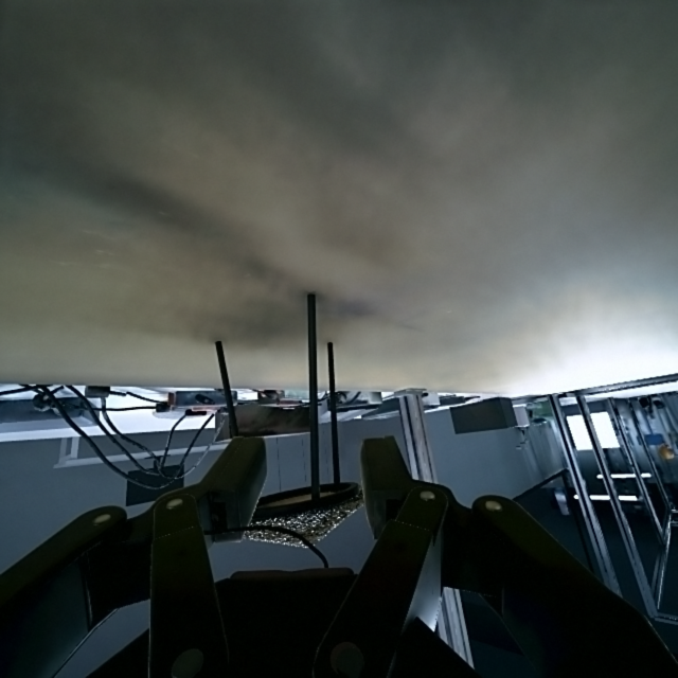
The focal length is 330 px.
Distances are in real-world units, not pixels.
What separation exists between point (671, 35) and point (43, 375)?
44.7cm

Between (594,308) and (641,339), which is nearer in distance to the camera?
(594,308)

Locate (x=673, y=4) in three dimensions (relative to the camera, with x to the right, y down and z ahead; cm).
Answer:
(8.4, -8.4, 8.3)

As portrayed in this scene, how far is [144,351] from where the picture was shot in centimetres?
28.2

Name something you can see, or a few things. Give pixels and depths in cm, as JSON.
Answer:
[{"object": "black tripod", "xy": [271, 511], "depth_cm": 19.6}, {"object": "dark box", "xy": [503, 417], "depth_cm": 147.1}]

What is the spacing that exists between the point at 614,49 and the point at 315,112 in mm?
85

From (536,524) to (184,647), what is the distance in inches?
3.41

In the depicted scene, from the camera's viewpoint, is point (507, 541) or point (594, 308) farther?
point (594, 308)

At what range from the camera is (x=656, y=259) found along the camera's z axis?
9.12 inches

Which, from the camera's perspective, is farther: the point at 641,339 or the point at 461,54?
the point at 641,339

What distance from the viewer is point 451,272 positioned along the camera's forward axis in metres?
0.212

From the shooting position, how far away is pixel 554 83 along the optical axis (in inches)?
3.91

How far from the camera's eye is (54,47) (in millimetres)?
76

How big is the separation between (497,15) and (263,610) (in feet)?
0.483

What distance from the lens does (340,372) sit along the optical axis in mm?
472

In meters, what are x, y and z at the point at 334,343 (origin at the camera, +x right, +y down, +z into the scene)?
(-0.005, 0.005, 0.332)

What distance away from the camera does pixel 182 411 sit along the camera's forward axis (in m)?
0.567

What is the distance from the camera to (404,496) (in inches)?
4.58
